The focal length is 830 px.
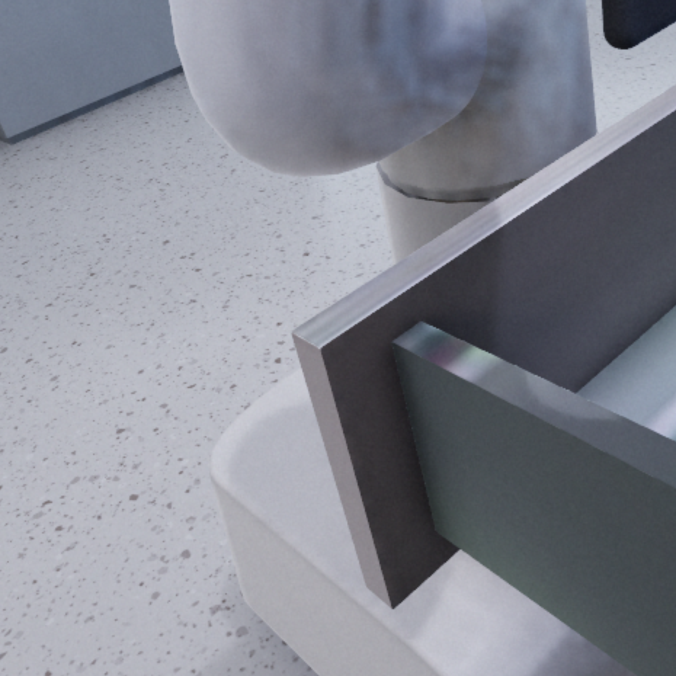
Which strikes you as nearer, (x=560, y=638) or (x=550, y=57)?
(x=550, y=57)

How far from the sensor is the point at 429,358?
302mm

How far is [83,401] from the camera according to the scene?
1.613 m

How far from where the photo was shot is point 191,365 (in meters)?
1.628

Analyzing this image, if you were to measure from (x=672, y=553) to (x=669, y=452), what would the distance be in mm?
32

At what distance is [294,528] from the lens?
0.840 m

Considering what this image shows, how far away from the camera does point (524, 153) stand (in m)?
0.492

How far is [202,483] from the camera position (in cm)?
135.3

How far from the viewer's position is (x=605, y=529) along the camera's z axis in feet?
0.881

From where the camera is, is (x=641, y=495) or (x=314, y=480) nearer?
(x=641, y=495)

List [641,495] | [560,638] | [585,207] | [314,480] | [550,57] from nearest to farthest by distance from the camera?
1. [641,495]
2. [585,207]
3. [550,57]
4. [560,638]
5. [314,480]

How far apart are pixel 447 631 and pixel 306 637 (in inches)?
10.36

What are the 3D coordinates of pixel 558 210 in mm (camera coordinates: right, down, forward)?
(98, -57, 355)

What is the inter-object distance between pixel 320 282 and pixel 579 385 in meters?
1.371

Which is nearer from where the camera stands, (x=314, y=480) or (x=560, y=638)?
(x=560, y=638)

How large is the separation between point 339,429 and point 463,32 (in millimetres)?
213

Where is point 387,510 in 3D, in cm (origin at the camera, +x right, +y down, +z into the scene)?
(2.1, 7.2, 35.1)

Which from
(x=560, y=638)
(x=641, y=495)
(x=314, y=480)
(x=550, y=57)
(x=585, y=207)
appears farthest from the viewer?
(x=314, y=480)

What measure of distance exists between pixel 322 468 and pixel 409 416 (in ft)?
1.878

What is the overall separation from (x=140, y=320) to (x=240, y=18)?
1533 mm

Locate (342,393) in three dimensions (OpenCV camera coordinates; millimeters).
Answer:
(2, 20, 309)

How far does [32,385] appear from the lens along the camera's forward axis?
5.571 ft

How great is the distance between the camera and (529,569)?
1.066 feet
